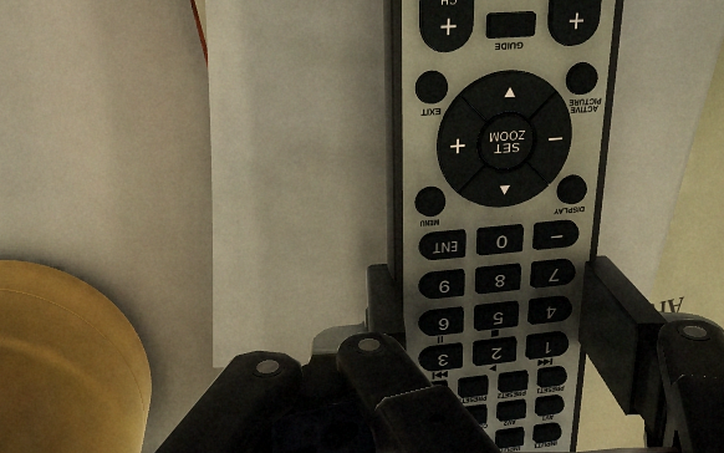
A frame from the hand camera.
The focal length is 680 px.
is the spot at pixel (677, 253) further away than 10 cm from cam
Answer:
Yes.
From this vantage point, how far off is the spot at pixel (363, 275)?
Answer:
~19.8 cm.
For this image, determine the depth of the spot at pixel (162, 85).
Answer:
~21.2 cm.
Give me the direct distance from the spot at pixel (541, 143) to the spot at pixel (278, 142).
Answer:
~7.0 cm.
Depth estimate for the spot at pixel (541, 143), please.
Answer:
~14.7 cm.
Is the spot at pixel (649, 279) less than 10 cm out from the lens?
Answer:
No.
